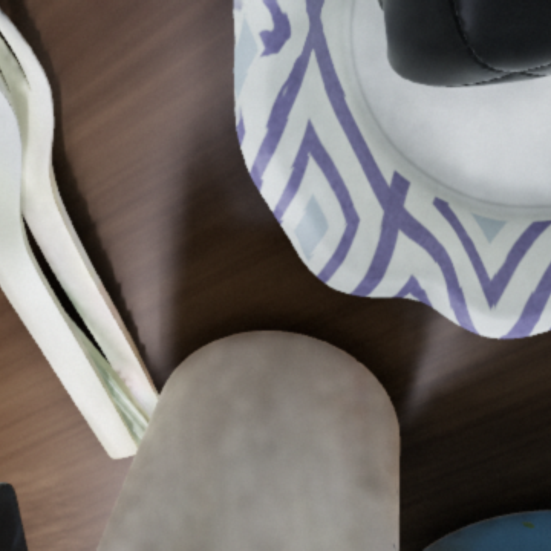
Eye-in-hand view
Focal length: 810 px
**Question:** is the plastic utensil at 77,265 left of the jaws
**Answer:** yes

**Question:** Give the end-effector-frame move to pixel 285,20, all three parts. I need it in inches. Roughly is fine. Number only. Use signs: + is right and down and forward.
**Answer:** (-1, -2, 3)

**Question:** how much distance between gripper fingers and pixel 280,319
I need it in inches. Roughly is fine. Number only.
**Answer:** 5

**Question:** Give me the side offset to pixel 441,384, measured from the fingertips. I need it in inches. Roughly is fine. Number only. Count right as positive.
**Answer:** 1

